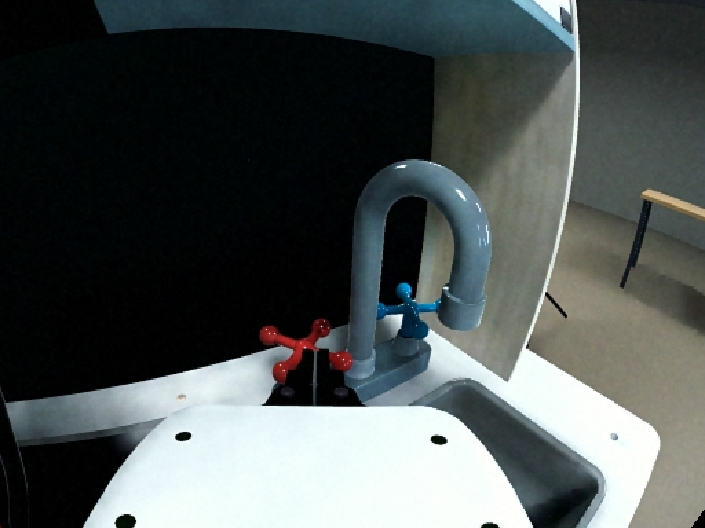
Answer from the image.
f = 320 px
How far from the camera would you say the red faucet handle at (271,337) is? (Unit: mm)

Roughly 190 millimeters.

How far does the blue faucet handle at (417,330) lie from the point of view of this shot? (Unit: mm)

Estimated at 205 millimeters.

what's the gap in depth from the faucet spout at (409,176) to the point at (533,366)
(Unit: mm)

Something like 109 millimeters.

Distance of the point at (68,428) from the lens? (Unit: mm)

148 millimeters, roughly.

